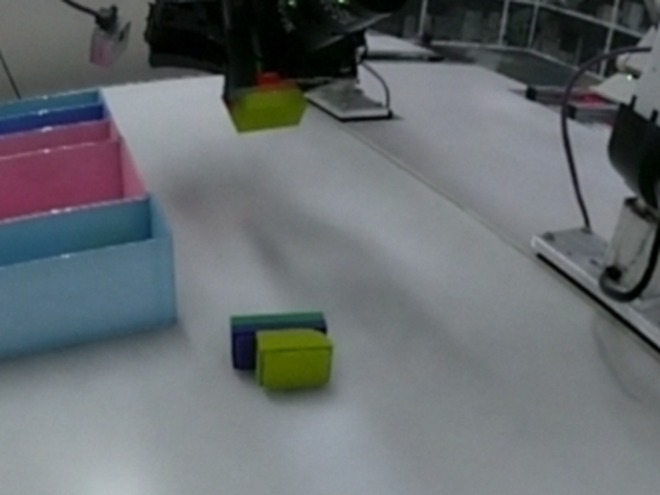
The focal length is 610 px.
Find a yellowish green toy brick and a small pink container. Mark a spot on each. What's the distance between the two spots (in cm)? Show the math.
Yellowish green toy brick: pixel (273, 114), depth ≈ 52.7 cm
Small pink container: pixel (12, 142), depth ≈ 57.7 cm
Offset in the image plane ≈ 28.8 cm
Depth offset = 57.7 - 52.7 = 5.0 cm
Distance = √(offset in the image plane² + depth offset²) = √(28.8² + 5.0²) = 29.2 cm
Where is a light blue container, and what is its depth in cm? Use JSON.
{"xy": [52, 273], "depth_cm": 38.2}
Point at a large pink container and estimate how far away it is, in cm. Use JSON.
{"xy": [68, 166], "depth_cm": 55.2}
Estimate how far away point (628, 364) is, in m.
0.453
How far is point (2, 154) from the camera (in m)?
0.579
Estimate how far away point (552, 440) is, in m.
0.380
